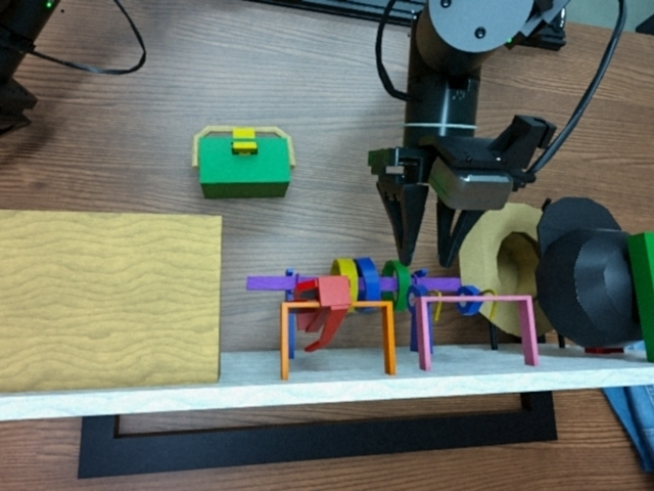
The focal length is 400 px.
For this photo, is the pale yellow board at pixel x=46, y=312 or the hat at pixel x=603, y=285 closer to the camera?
the pale yellow board
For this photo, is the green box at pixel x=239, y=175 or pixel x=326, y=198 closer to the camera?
the green box at pixel x=239, y=175
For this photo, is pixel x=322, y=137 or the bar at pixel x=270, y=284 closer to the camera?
the bar at pixel x=270, y=284
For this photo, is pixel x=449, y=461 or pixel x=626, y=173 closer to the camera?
pixel x=449, y=461
